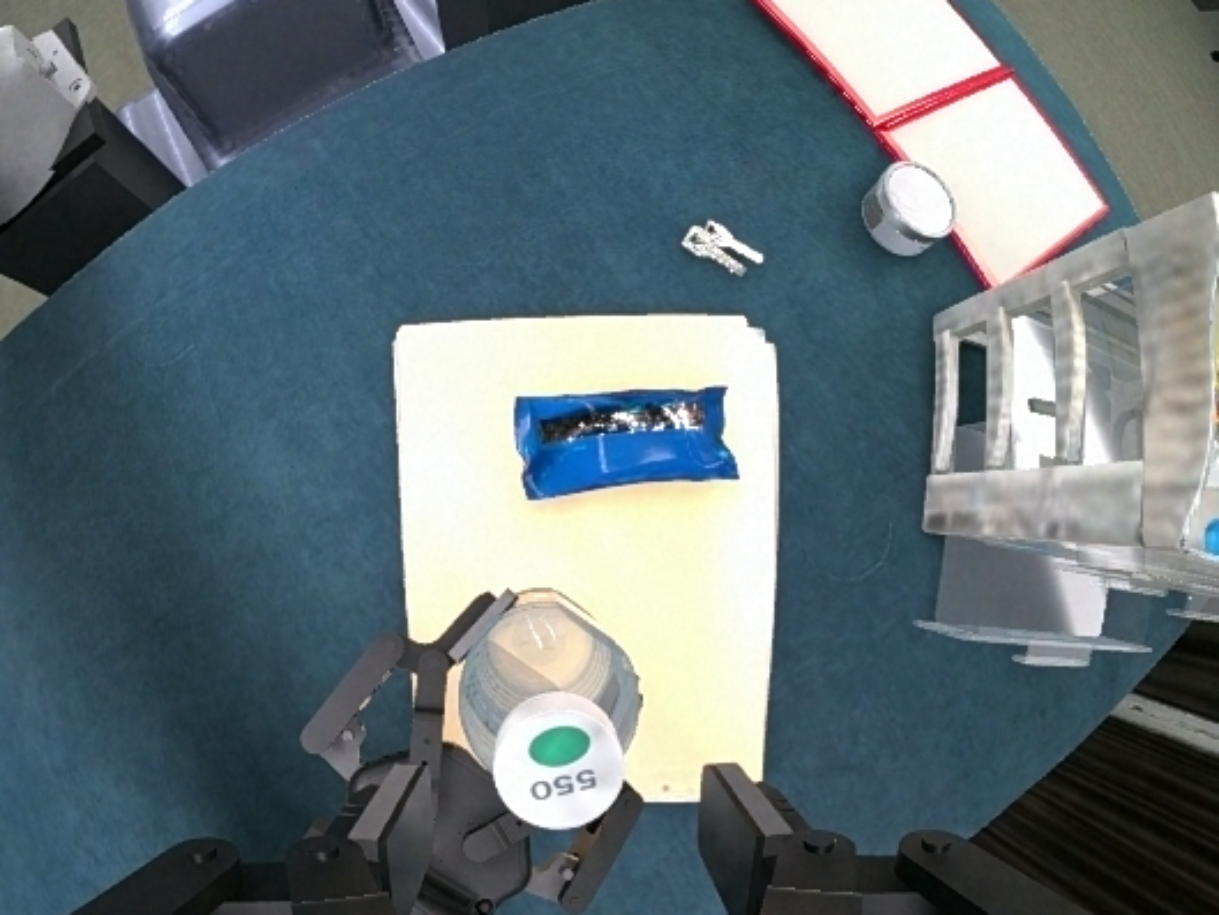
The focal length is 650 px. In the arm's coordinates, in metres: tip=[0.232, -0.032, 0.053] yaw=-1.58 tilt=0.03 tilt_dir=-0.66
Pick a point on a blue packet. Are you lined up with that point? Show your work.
Blue packet: pixel (568, 457)
Where the gripper would land: (562, 779)
Offset right in the picture: about 0.010 m
Offset up in the picture: about 0.100 m
Picture right, in the arm's axes = (cos(yaw), sin(yaw)) = (cos(-1.58), sin(-1.58)) = (-0.009, -1.000)
Picture up, in the arm's axes = (-sin(yaw), cos(yaw)) = (1.000, -0.009)
Move = offset right * picture right + offset up * picture up = 0.010 * (-0.009, -1.000) + 0.100 * (1.000, -0.009) = (0.100, -0.011) m
Target = tip + move = (0.232, -0.032) + (0.100, -0.011) = (0.332, -0.043) m
Distance to move = sqrt(0.100^2 + (-0.011)^2) = 0.101 m
Lined up (within 0.02 m)? 0.101 >= 0.02, so no
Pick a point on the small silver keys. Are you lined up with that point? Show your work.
Small silver keys: pixel (720, 238)
Where the gripper would land: (562, 779)
Offset right in the picture: about 0.108 m
Offset up in the picture: about 0.245 m
Picture right, in the arm's axes = (cos(yaw), sin(yaw)) = (cos(-1.58), sin(-1.58)) = (-0.009, -1.000)
Picture up, in the arm's axes = (-sin(yaw), cos(yaw)) = (1.000, -0.009)
Move = offset right * picture right + offset up * picture up = 0.108 * (-0.009, -1.000) + 0.245 * (1.000, -0.009) = (0.244, -0.110) m
Target = tip + move = (0.232, -0.032) + (0.244, -0.110) = (0.476, -0.142) m
Distance to move = sqrt(0.244^2 + (-0.110)^2) = 0.268 m
Lined up (within 0.02 m)? 0.268 >= 0.02, so no
